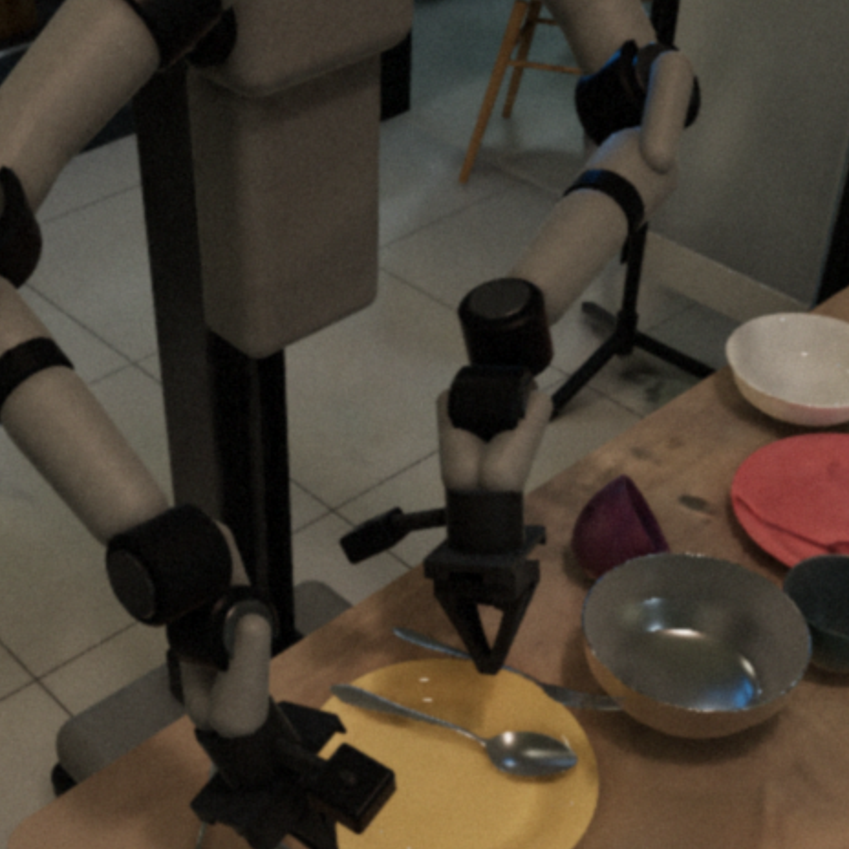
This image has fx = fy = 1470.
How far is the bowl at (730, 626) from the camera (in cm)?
114.0
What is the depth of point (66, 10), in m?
1.036
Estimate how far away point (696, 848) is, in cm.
108.2
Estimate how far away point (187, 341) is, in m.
1.574
